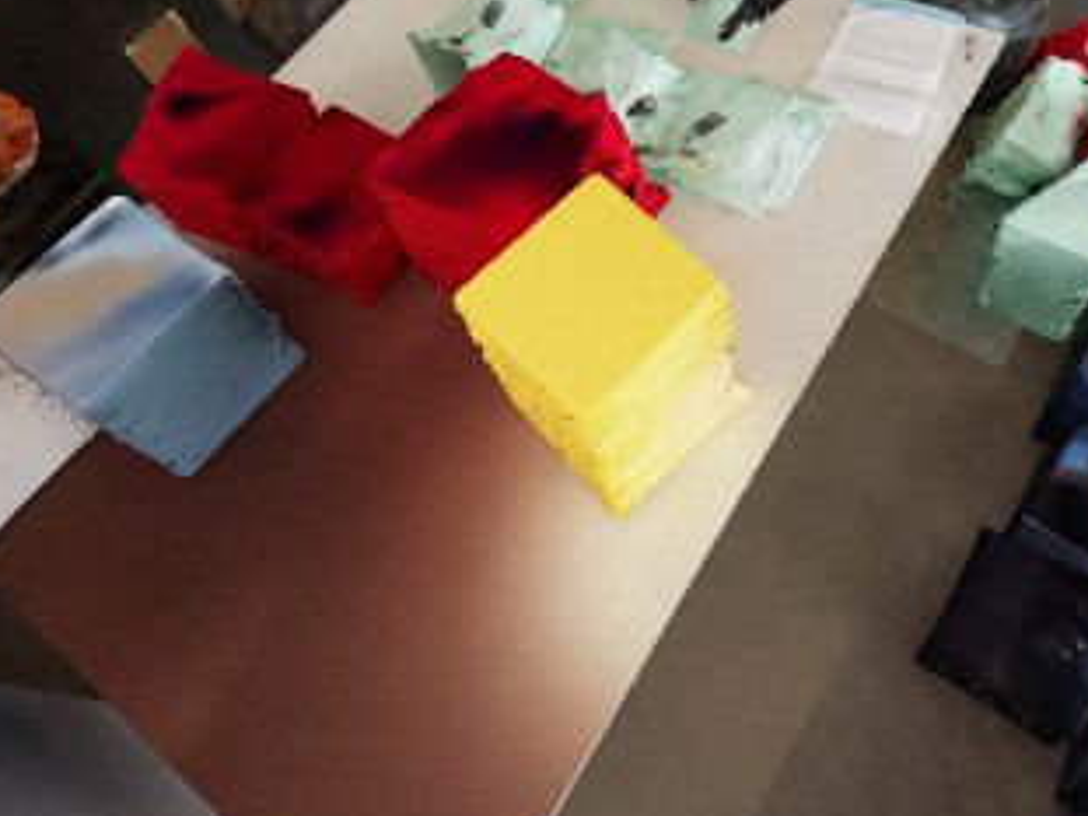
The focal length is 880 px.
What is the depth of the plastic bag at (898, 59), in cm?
244.8
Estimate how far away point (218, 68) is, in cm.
225.1
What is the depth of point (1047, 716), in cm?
217.8
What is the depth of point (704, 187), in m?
2.208
